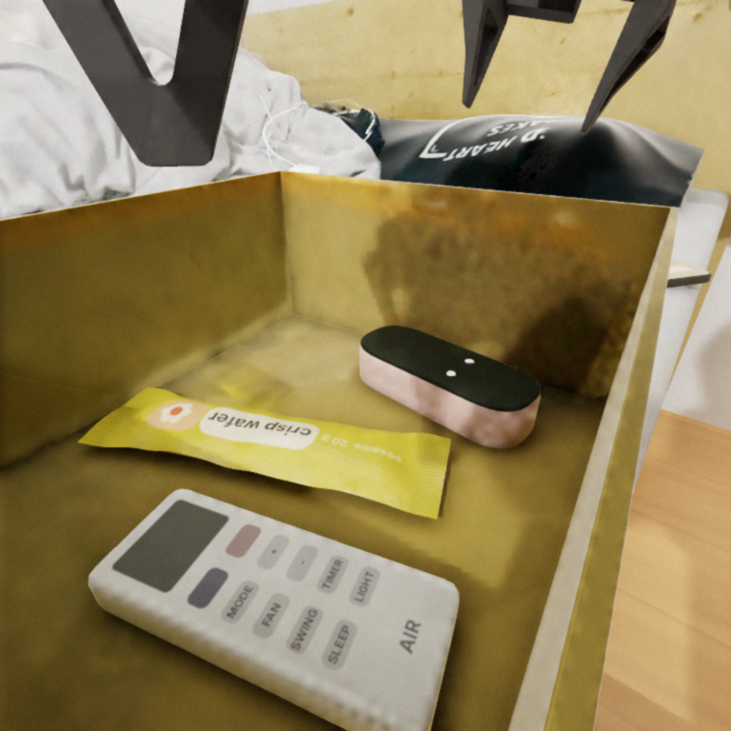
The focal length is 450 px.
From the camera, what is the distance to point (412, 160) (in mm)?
938

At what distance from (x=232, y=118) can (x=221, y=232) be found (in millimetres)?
927

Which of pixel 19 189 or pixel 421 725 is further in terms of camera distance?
pixel 19 189

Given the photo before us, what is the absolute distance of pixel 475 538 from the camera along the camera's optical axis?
0.604 feet

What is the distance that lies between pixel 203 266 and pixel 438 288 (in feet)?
0.495

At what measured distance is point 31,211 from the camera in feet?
2.308

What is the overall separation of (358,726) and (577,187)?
73.6cm

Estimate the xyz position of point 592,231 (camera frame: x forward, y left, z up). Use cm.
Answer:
(23.0, -11.6, 6.8)

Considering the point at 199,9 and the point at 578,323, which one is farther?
the point at 578,323

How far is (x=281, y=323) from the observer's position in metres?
0.361

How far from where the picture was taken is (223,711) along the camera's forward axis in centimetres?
13.2

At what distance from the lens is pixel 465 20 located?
0.322m

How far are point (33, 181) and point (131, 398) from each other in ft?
2.236

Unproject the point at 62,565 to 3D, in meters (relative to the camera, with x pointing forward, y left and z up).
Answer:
(0.174, 0.117, -0.078)

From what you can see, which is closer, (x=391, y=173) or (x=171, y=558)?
(x=171, y=558)

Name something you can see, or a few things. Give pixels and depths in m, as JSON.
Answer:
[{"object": "yellow snack packet", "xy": [279, 448], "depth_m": 0.209}, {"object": "white remote control", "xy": [387, 614], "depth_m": 0.140}, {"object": "black pink rounded block", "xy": [402, 355], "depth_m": 0.261}]

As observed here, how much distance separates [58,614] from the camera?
157mm

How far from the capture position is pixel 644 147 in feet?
2.428
